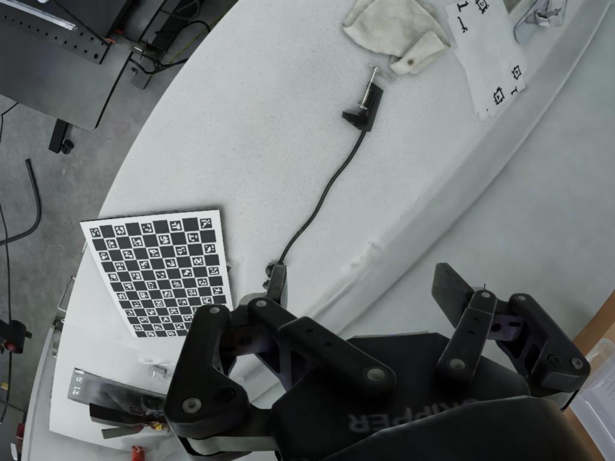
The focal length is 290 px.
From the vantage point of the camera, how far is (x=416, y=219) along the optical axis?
707 mm

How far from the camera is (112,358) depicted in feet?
2.267

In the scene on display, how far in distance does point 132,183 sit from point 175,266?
198 mm

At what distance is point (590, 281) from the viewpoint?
34.3 cm

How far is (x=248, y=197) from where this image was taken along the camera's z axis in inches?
21.81

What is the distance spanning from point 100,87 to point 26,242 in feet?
5.135

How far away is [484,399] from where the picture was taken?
2.46 inches

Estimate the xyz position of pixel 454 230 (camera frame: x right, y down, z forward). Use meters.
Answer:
(0.348, 0.001, 0.624)

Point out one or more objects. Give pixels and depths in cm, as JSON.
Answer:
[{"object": "checkerboard calibration board", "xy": [133, 261], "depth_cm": 53.3}, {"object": "black clamp", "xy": [364, 123], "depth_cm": 51.1}, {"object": "cream towel", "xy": [388, 20], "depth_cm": 41.2}, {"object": "white paper sheets", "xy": [492, 68], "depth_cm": 52.9}]

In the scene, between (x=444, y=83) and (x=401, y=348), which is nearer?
(x=401, y=348)

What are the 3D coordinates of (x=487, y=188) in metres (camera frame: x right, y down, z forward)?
(0.431, -0.100, 0.598)

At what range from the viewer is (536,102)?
0.544 m

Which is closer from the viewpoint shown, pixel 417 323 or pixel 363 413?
pixel 363 413

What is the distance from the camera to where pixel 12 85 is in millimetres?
298

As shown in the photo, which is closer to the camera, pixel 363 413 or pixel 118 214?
pixel 363 413

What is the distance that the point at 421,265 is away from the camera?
65.5cm

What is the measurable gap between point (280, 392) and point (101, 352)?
565mm

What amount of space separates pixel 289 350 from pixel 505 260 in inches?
22.94
